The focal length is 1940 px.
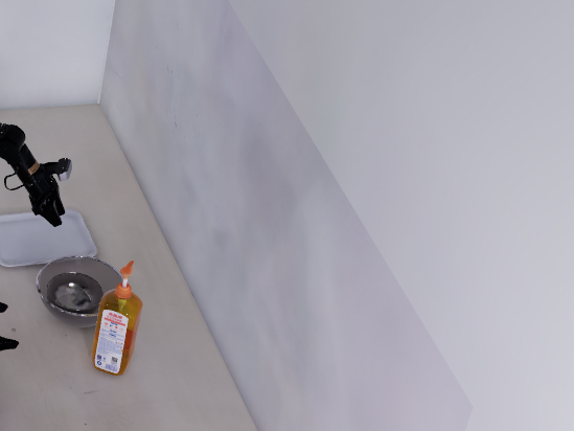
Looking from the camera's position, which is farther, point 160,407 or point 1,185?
point 1,185

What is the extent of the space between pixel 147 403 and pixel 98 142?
3.255ft

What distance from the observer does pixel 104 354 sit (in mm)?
4472

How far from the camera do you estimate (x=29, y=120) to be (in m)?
5.22

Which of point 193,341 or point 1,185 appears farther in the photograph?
point 1,185

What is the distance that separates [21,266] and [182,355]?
476 millimetres

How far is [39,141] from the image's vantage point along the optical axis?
5.15 meters

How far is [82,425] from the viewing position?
4.36 m

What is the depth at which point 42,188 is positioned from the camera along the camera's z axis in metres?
4.53

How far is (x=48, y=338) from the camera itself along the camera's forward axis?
4.56 metres

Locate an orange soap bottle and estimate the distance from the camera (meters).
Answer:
(123, 317), 4.392 meters

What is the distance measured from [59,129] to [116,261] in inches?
21.72

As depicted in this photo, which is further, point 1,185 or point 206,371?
point 1,185

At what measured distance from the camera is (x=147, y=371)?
14.883ft

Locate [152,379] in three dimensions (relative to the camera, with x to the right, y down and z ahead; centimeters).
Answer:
(-31.5, 38.2, 452.0)

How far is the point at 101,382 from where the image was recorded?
14.695 feet

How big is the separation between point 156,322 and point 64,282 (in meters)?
0.24

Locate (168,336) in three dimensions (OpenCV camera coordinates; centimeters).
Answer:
(-28.3, 29.0, 464.7)
